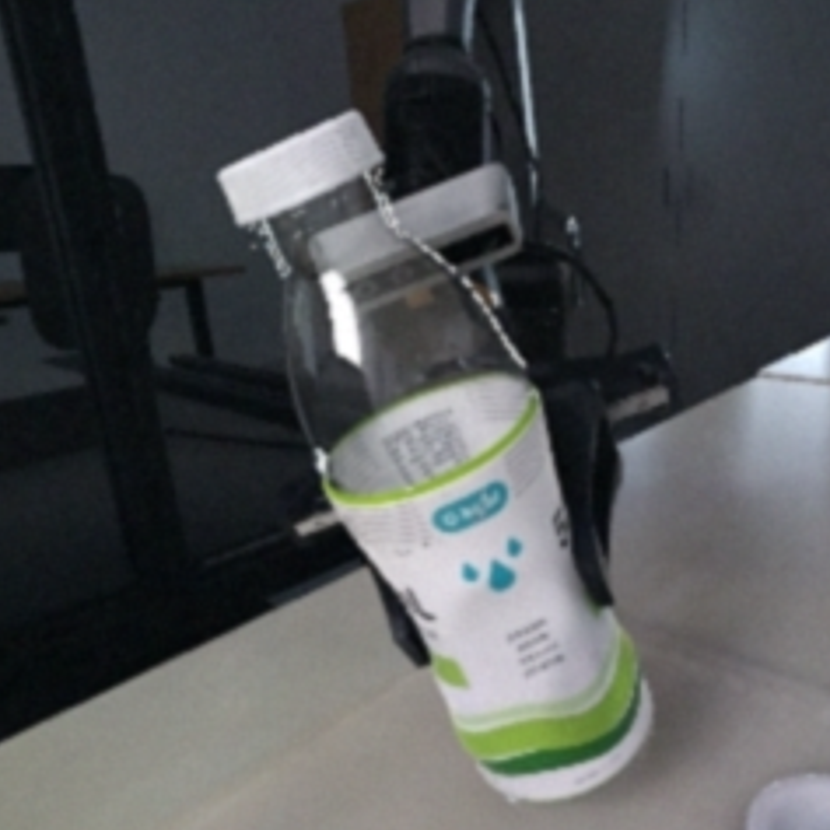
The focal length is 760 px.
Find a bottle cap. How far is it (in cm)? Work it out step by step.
Pixel: (253, 176)
Edges: (227, 201), (374, 136)
Apparent size = sqrt((374 - 227)^2 + (201 - 136)^2) = 161 px
Physical size: about 3.9 cm
Distance = focal length * physical size / apparent size = 760 * 3.9 / 161 = 18.4 cm
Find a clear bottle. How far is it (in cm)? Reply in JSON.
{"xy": [450, 443], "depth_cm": 19.4}
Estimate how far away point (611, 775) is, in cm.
25.8
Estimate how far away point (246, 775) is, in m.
0.32
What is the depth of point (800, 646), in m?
0.39
